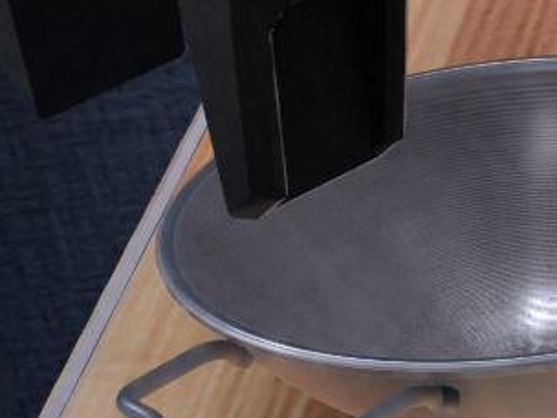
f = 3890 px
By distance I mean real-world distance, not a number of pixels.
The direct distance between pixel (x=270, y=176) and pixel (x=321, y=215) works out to 8.2 cm.
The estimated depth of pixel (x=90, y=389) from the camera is 58.3 cm.
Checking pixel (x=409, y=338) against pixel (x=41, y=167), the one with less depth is pixel (x=409, y=338).
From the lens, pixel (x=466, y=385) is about 51.1 cm away.
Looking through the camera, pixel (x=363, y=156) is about 51.5 cm away.
